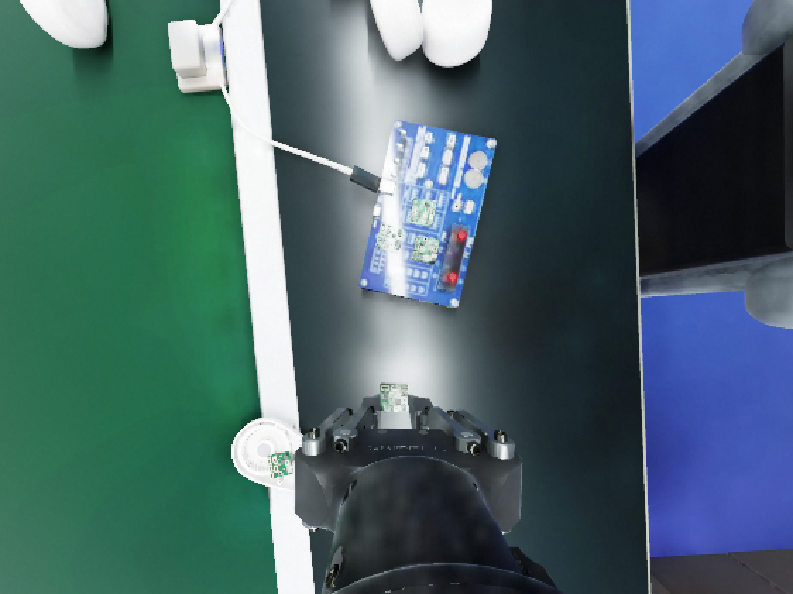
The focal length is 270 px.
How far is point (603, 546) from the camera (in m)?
0.295
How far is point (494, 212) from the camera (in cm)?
28.3
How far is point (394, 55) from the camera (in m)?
0.252
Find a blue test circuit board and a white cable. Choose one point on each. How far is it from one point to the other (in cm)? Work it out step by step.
Blue test circuit board: pixel (457, 174), depth ≈ 26.5 cm
White cable: pixel (360, 177), depth ≈ 25.9 cm
Difference across the image ≈ 9.5 cm
Depth difference = 26.5 - 25.9 = 0.6 cm
Straight-line distance = √(difference across the image² + depth difference²) = √(9.5² + 0.6²) = 9.5 cm
